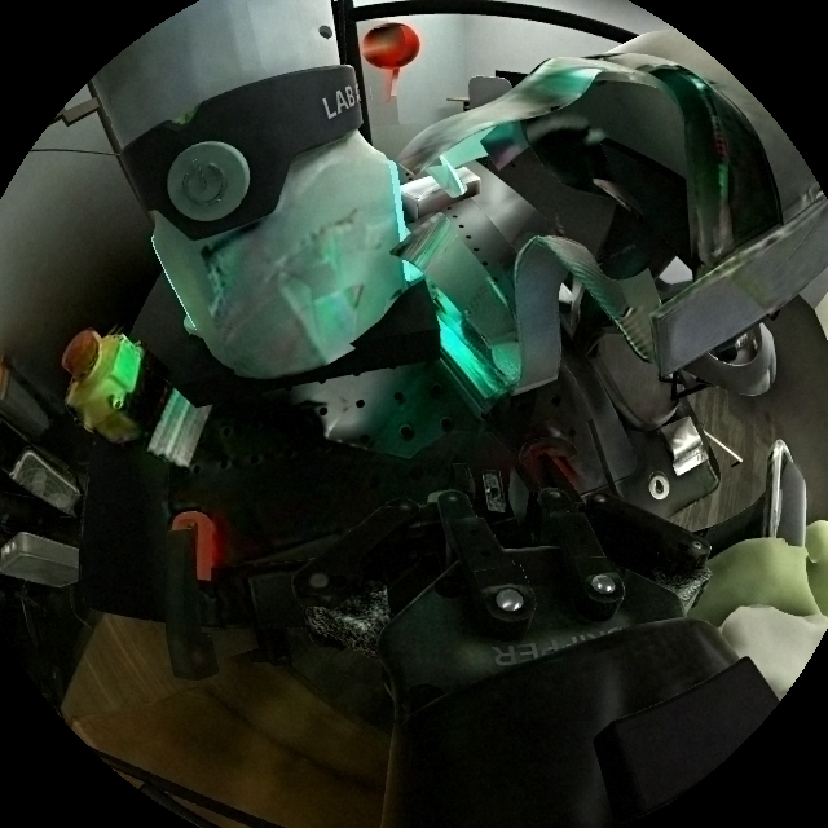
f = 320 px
Query: How far do you have to raise or lower the gripper, in its own frame, to point straight at point (507,348), in cm? Leave out the unit. Count up as positive.
Result: 6.8
Query: What is the projected distance from the fingertips to the stop button located at (131,382) along the approach direction, in cm? Leave out the unit.
Result: 2.4
Query: In the photo, does the stop button located at (131,382) appear to the left of the hand?
Result: yes
Query: What tool-frame translation puts the tip on point (540,333), in cm? Leave out the unit. Use signs: + is right and up and forward.
Result: [2.8, 7.8, 1.1]
Query: Find: distance between gripper tips and point (474,286). Use cm. Leave out the unit.
Result: 10.6
Query: How far ahead, along the approach direction, is point (507,348) from the gripper fingers, in cm? Leave out the unit.
Result: 4.1
